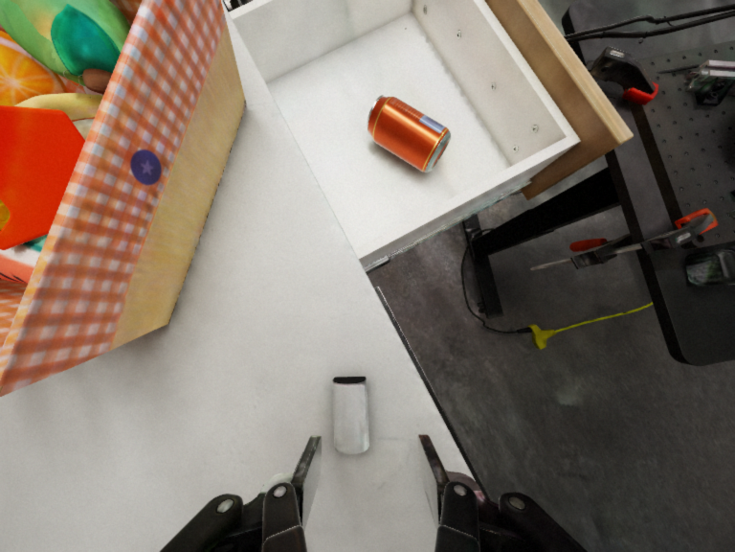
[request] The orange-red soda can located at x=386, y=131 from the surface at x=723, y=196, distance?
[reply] 19.6 inches.
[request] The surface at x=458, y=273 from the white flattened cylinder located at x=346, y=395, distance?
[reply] 39.7 inches.
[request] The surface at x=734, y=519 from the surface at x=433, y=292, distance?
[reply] 62.4 inches.
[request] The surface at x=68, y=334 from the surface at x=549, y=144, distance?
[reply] 19.5 inches.
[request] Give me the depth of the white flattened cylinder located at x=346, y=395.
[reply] 6.7 inches.
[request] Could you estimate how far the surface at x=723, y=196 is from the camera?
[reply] 12.4 inches.
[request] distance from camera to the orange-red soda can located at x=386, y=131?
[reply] 12.8 inches.
